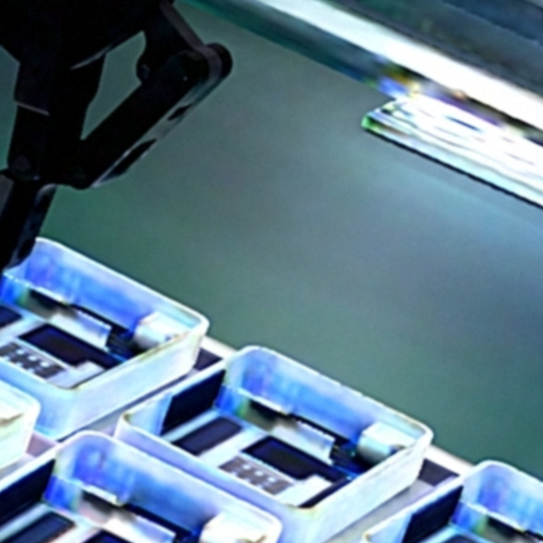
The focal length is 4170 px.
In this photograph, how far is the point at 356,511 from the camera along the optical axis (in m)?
1.282

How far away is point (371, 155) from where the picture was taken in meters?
1.764

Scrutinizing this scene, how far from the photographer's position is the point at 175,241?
159.1 cm

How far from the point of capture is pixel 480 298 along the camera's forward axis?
64.73 inches

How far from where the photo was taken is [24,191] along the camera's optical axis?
1291 mm

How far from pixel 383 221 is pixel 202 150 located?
0.079 metres

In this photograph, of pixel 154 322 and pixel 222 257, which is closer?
pixel 154 322

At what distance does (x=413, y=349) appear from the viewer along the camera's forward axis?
1568mm

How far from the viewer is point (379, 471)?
50.61 inches

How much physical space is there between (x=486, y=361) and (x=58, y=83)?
35.3 cm

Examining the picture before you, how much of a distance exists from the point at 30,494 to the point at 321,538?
0.329 feet

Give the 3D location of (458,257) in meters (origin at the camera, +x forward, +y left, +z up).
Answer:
(1.681, -0.075, 0.006)

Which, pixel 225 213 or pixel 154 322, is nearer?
pixel 154 322

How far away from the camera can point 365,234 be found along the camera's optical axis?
1670 mm

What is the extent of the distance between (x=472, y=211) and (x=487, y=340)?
14.6 centimetres

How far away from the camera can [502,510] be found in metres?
1.327

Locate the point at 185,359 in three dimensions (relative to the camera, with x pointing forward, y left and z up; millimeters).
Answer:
(1345, 28, -28)

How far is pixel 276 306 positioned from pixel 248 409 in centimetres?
23.4

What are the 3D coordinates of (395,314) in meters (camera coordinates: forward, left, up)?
(1.596, -0.047, -0.017)

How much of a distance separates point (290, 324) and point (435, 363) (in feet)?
0.188
